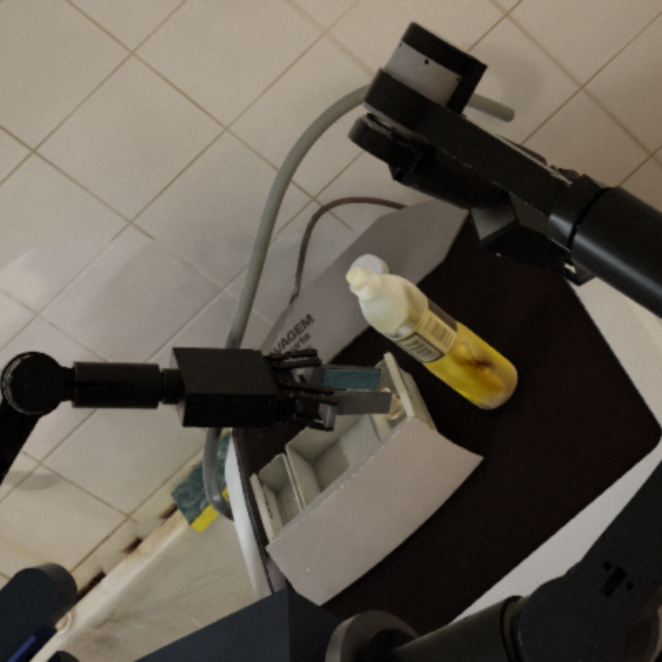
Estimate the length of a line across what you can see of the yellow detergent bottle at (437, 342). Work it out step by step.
True size ≈ 5.4 cm
Opposite edges: (422, 363), (455, 320)
Apparent size = √((455 − 422)² + (363 − 320)²) = 54 px
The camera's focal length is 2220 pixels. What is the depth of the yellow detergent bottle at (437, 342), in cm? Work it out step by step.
Depth = focal length × true size / apparent size = 2220 × 5.4 / 54 = 222.0 cm
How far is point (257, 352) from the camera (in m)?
2.297
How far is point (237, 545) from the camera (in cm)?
276.6
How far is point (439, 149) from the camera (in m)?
1.736
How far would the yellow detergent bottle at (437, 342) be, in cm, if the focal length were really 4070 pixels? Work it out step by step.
Depth = focal length × true size / apparent size = 4070 × 5.4 / 54 = 407.0 cm
